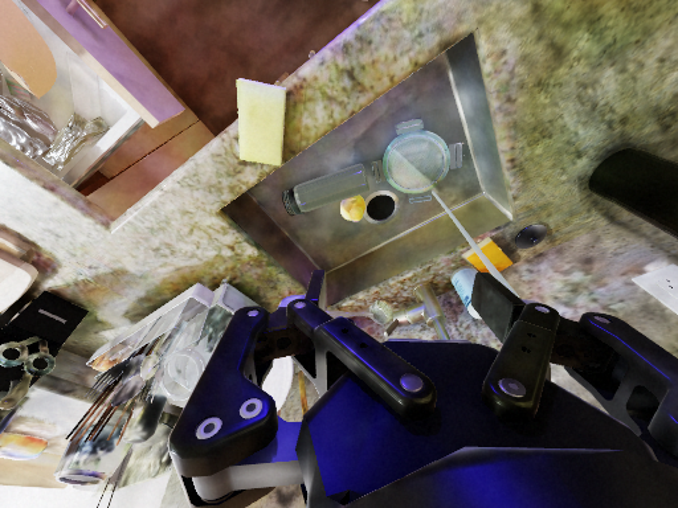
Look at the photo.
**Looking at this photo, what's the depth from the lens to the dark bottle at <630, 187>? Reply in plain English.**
Roughly 0.454 m.

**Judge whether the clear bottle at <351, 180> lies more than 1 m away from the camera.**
no

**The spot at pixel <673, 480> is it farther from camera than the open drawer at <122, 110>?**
no

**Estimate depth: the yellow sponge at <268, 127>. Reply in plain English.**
The depth is 0.409 m.

